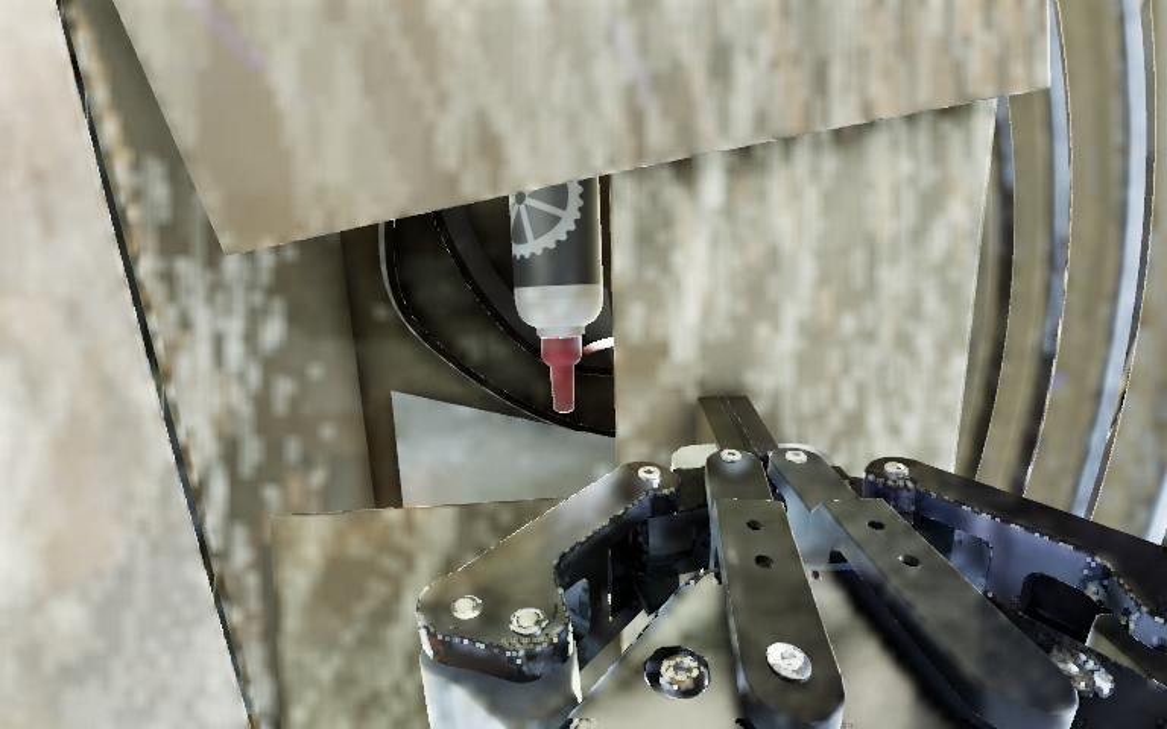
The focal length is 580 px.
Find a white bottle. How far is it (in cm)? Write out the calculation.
Pixel: (552, 290)
Opposite edges: (512, 260), (601, 256)
Size in the image = √((601 − 512)² + (260 − 256)²) = 89 px
True size ≈ 3.8 cm
Distance from the camera = focal length × true size / size in the image = 580 × 3.8 / 89 = 24.8 cm
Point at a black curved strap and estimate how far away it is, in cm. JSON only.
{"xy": [524, 333], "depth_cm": 26.3}
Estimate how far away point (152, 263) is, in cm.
14.4
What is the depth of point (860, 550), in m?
0.089
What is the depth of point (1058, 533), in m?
0.096
